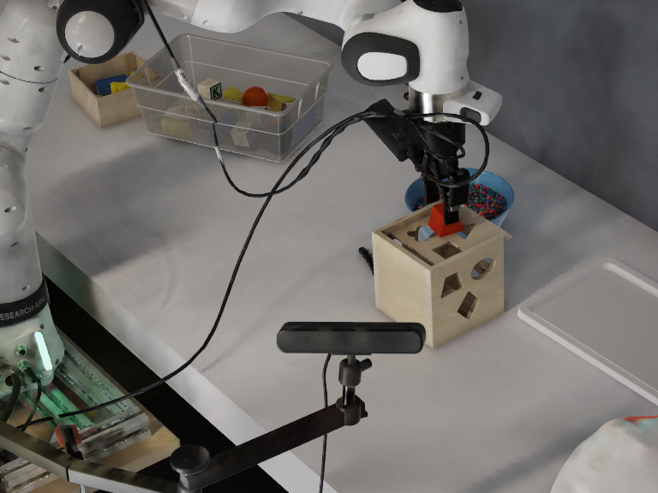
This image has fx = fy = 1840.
**Checking: how far is the wooden shape sorter box at (407,276) from my camera right now? Measure in cm. A rough figure will do. Answer in a sentence.**
It's 271cm away.

**I'm checking: the plastic lid at (603,323) further than 110cm from the camera?**
Yes

**How far is it from the spot at pixel (576,247) over to the wooden shape sorter box at (407,276)? Measure in cm. A rough figure will do. Tell me briefly.**
Close to 36cm.

**Is the spot at pixel (243,354) less than 600cm out from the lens?**
Yes

